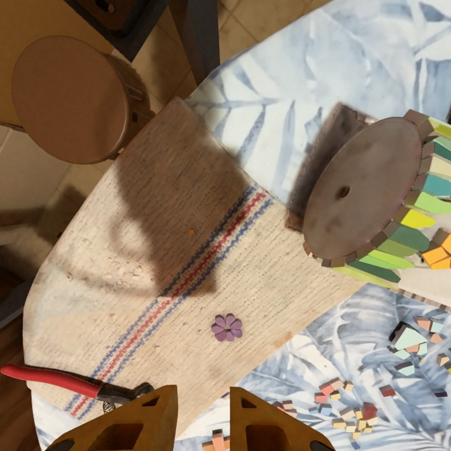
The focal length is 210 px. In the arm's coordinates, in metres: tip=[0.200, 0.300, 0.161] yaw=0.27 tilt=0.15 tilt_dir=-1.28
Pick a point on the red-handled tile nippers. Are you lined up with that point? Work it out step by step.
Red-handled tile nippers: at (47, 374)
Spot straight below the gripper: (217, 252)
Error right in the image ≈ -0.208 m
Error up in the image ≈ -0.157 m
Image right, in the arm's axes = (cos(yaw), sin(yaw)) = (cos(0.27), sin(0.27)) = (0.964, 0.267)
Image up, in the arm's axes = (-sin(yaw), cos(yaw)) = (-0.267, 0.964)
Move = error right × image right + error up × image up = -0.208 × (0.964, 0.267) + (-0.157) × (-0.267, 0.964) = (-0.159, -0.207) m
Goal = tip + move = (0.200, 0.300) + (-0.159, -0.207) = (0.041, 0.093) m
Distance to move = √((-0.159)² + (-0.207)²) = 0.261 m
Lined up (within 0.02 m)? 0.261 ≥ 0.02, so no
